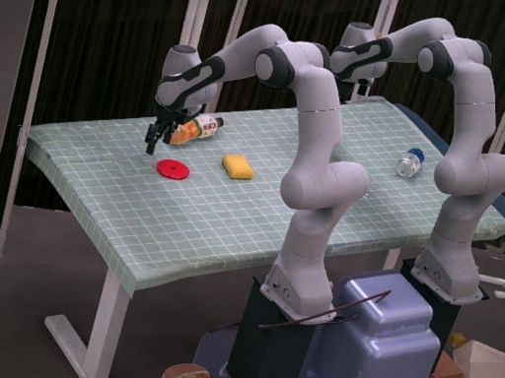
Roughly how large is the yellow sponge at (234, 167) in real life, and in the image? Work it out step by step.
Real size ≈ 7.7 cm
Endpoints: (224, 167), (250, 167)
Apparent size = 250 − 224 = 26 px
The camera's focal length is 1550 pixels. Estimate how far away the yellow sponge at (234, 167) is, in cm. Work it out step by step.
Distance from the camera = focal length × real size / apparent size = 1550 × 7.7 / 26 = 459.0 cm
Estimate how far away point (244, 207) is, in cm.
443.1
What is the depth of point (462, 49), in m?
4.238
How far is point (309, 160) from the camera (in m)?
3.905
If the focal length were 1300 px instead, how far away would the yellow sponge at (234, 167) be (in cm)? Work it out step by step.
Distance from the camera = focal length × real size / apparent size = 1300 × 7.7 / 26 = 385.0 cm
